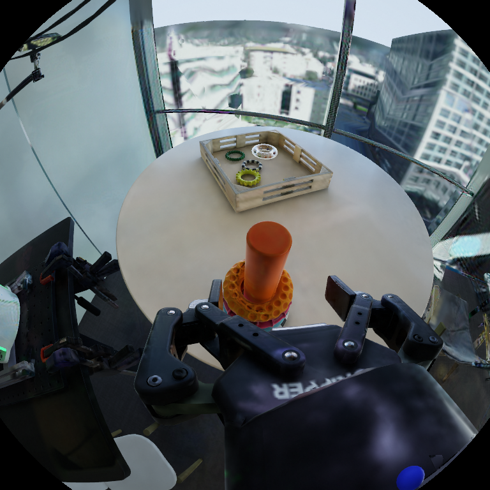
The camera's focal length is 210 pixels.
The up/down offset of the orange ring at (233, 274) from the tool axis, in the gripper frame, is 0.03 metres down.
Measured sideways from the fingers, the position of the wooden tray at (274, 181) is 0.08 metres right.
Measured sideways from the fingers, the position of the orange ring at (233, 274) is 0.04 metres left.
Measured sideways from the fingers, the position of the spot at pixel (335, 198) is 0.24 metres right.
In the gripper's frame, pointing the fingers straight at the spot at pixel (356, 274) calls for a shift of 0.21 metres right and 0.08 metres down.
